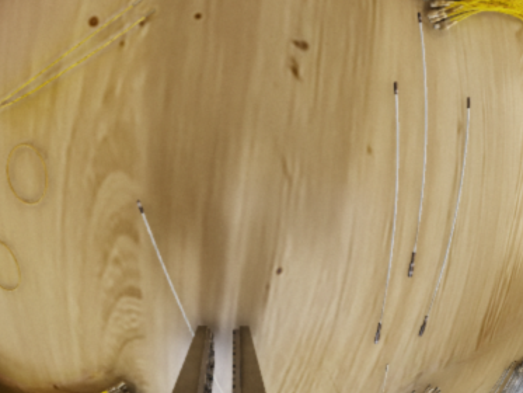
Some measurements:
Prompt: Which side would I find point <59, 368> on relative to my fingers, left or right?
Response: left

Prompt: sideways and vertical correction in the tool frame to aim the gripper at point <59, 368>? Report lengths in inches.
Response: 4.1 to the left, 1.4 down

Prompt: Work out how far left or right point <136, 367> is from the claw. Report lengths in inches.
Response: 1.9 to the left

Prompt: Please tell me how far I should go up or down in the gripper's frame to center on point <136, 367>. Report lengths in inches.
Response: 0.9 down

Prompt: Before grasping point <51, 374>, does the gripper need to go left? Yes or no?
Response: yes

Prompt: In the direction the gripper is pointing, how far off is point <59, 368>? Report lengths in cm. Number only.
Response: 0.8

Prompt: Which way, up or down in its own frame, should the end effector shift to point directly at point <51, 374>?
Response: down

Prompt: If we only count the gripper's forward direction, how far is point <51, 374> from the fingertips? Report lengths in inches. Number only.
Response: 0.3

